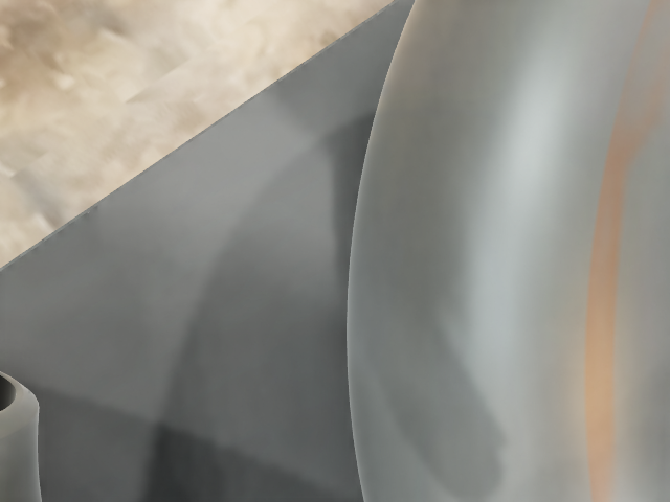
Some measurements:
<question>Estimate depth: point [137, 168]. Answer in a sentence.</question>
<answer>Relative to the camera, point [137, 168] sits at a depth of 1390mm.</answer>
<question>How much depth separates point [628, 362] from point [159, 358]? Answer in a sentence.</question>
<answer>The depth gap between point [628, 362] and the farther point [159, 358] is 83mm.</answer>
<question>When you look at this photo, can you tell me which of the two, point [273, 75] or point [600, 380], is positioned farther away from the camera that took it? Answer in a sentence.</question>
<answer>Of the pair point [273, 75] and point [600, 380], the one farther out is point [273, 75].</answer>
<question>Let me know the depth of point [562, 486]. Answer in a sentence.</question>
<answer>The camera's distance to point [562, 486] comes out to 141mm.</answer>
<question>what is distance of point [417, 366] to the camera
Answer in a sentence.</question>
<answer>The camera's distance to point [417, 366] comes out to 157mm.</answer>
